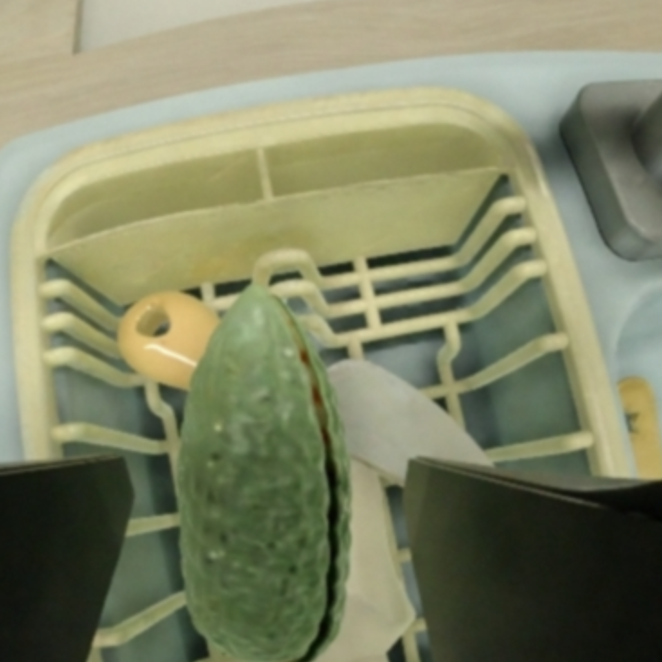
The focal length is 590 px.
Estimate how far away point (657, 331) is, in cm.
19.2
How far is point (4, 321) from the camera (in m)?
0.144
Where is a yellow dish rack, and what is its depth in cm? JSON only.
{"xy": [161, 199], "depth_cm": 16.2}
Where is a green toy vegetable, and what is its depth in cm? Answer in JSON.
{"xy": [237, 433], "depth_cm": 12.2}
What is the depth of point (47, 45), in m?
0.269
